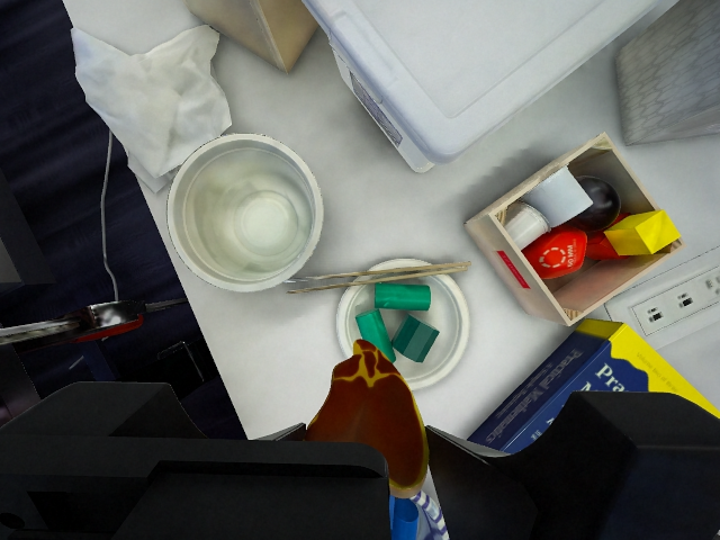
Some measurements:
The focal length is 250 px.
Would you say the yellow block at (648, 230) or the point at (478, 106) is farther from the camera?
The more distant is the yellow block at (648, 230).
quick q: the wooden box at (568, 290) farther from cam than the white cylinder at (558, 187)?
yep
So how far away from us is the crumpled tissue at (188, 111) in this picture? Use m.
The depth is 0.272 m.
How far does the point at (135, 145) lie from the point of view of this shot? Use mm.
I'd estimate 263 mm.
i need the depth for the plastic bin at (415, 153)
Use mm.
It's 240 mm away.
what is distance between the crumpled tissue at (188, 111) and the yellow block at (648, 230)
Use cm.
About 46.8 cm, straight-line.
